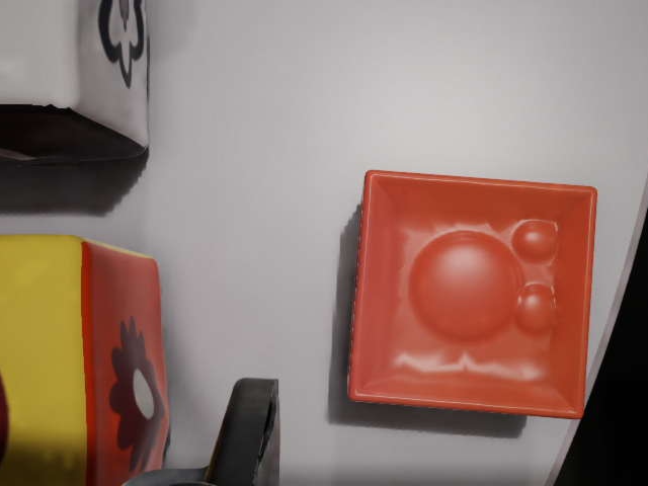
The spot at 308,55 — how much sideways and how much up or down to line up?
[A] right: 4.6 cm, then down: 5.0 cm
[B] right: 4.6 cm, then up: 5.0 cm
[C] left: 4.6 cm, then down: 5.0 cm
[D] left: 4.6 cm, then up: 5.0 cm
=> D
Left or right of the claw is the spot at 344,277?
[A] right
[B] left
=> B
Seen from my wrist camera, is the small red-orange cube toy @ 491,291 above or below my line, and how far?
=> up: 0.3 cm
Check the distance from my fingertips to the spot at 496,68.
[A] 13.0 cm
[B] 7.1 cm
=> A
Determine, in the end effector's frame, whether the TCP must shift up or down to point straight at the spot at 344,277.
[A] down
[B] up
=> A
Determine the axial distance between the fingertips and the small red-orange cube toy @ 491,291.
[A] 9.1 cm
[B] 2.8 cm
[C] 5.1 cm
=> C
